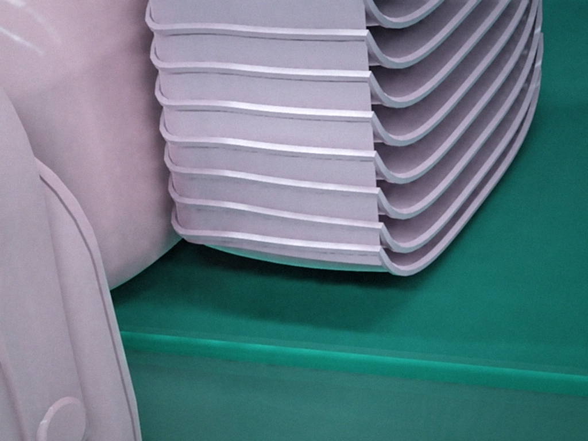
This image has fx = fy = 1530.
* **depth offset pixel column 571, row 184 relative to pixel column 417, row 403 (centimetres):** 6
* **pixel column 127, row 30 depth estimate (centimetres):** 38
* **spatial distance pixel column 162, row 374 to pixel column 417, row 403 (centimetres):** 7
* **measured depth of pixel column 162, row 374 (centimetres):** 39
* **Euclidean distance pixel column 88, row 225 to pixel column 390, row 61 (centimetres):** 8
